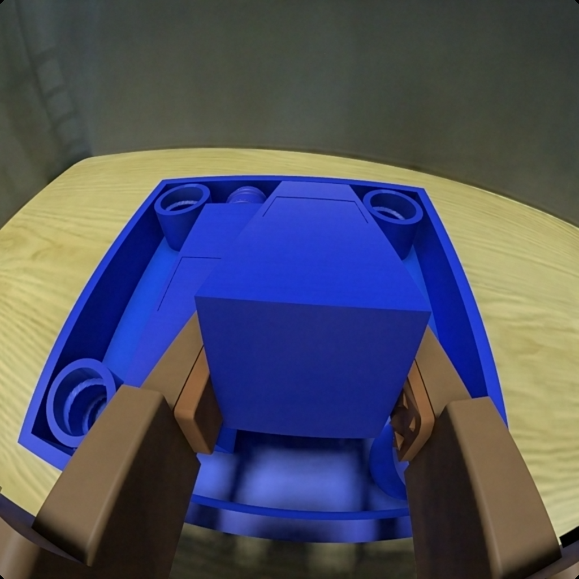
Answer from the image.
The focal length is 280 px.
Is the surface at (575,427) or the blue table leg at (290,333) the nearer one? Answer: The blue table leg at (290,333) is in front.
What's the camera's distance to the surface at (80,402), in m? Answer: The surface at (80,402) sits about 0.080 m away.
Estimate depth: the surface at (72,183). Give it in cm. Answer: Roughly 24.3 cm.
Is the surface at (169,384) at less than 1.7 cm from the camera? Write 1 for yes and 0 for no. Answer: 0
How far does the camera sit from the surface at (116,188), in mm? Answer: Roughly 217 mm.
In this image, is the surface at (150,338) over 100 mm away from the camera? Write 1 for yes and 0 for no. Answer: 0
